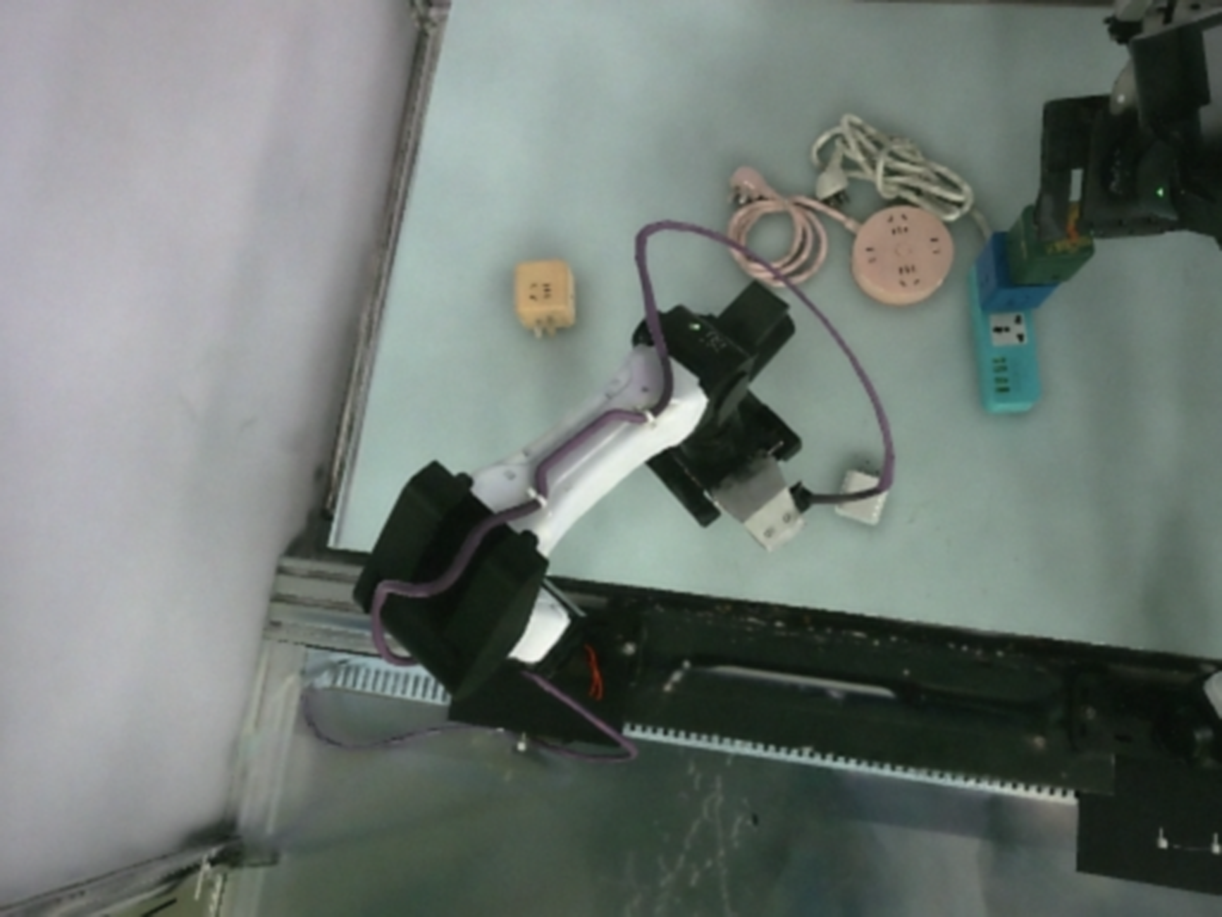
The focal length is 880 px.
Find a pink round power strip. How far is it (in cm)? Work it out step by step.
Position in the image: (893, 249)
Opposite edges: (849, 261), (951, 250)
Size in pixels = √((951 − 849)² + (261 − 250)²) = 103 px
Actual size ≈ 10.4 cm
Depth = focal length × actual size ÷ size in pixels = 880 × 10.4 ÷ 103 = 88.9 cm
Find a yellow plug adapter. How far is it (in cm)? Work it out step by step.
Position in the image: (538, 282)
Opposite edges: (545, 260), (545, 327)
Size in pixels = 327 − 260 = 67 px
Actual size ≈ 7.1 cm
Depth = focal length × actual size ÷ size in pixels = 880 × 7.1 ÷ 67 = 93.3 cm
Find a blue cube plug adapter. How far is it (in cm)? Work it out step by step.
Position in the image: (994, 280)
Opposite edges: (977, 255), (1034, 307)
Size in pixels = √((1034 − 977)² + (307 − 255)²) = 77 px
Actual size ≈ 7.7 cm
Depth = focal length × actual size ÷ size in pixels = 880 × 7.7 ÷ 77 = 88.0 cm
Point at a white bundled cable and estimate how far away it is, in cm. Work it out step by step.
Position in the image: (831, 177)
Opposite edges: (811, 159), (956, 174)
Size in pixels = √((956 − 811)² + (174 − 159)²) = 146 px
Actual size ≈ 15.4 cm
Depth = focal length × actual size ÷ size in pixels = 880 × 15.4 ÷ 146 = 92.8 cm
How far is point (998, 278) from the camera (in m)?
0.848
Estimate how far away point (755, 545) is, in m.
0.913
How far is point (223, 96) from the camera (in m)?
0.787
